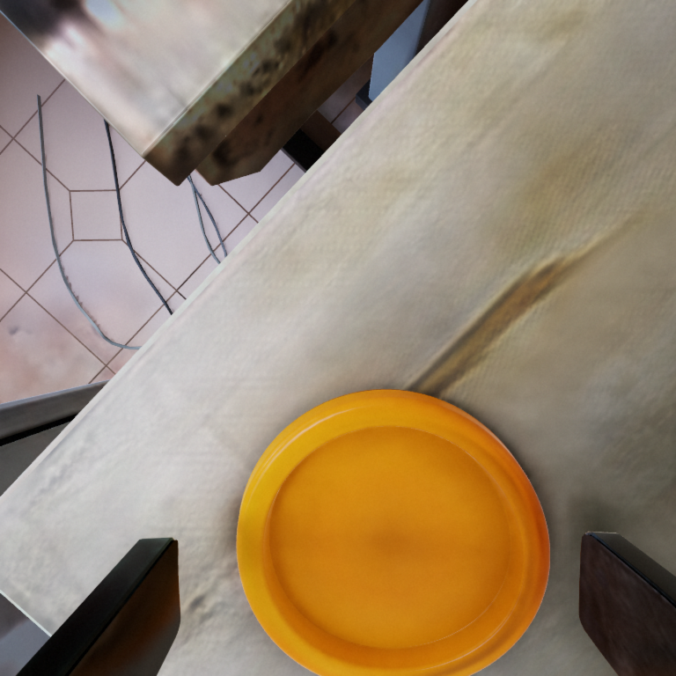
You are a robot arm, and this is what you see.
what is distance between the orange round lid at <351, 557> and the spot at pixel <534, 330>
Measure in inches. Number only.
3
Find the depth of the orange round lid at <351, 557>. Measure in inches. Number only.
3
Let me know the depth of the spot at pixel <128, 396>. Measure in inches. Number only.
3
